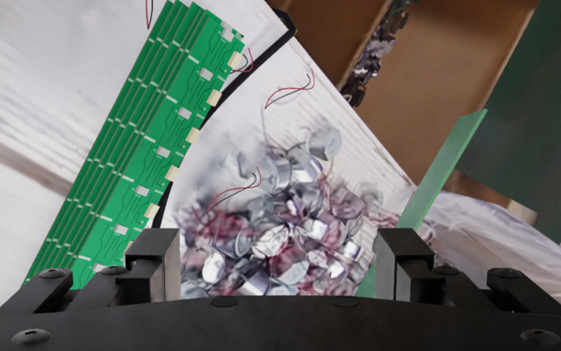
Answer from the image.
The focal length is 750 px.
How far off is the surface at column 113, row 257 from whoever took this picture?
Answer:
Approximately 375 millimeters.
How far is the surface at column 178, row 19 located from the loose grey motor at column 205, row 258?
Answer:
Approximately 151 millimeters.
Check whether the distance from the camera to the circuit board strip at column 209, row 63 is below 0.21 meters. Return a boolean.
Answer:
False
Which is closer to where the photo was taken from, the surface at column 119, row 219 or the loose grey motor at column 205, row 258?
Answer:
The surface at column 119, row 219.
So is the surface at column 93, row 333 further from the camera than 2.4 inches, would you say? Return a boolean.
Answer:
True
